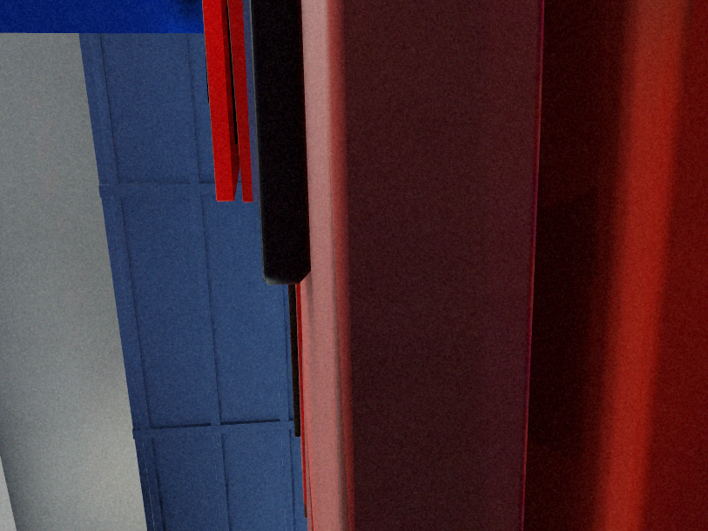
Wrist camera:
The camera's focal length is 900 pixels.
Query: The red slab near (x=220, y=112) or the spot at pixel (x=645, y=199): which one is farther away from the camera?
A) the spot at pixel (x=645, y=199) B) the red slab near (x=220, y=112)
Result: B
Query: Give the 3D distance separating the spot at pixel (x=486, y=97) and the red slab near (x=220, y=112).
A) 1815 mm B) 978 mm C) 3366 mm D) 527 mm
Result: B
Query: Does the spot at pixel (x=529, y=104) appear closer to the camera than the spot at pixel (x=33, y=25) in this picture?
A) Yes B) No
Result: A
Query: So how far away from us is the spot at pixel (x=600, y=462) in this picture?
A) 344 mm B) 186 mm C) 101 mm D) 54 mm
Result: C
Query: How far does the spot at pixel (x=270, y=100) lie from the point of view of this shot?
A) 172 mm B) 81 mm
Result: A
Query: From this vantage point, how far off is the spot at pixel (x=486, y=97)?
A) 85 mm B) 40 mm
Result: A
